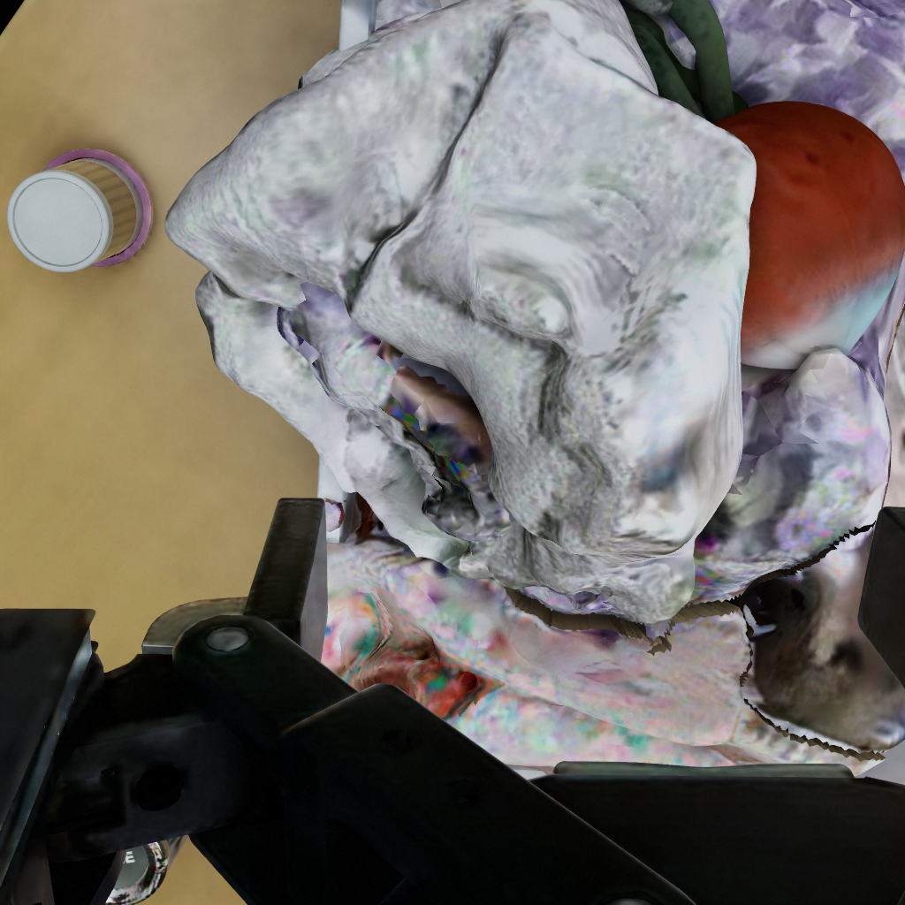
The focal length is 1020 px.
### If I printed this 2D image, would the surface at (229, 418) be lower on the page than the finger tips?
No.

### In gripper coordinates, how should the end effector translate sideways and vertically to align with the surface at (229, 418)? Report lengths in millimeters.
Left by 124 mm and down by 96 mm.

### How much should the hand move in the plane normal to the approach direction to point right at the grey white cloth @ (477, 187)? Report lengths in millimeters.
Left by 14 mm and up by 39 mm.

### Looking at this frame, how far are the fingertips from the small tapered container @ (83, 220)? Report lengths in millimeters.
305 mm.

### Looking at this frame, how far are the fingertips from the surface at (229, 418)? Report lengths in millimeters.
346 mm.

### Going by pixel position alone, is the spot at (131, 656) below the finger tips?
Yes.

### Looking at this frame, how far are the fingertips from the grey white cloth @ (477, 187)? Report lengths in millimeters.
125 mm.

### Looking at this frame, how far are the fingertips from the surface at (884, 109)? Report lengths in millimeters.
217 mm.

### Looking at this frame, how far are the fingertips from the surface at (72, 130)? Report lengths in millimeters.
364 mm.

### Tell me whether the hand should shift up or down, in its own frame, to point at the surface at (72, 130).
Up.

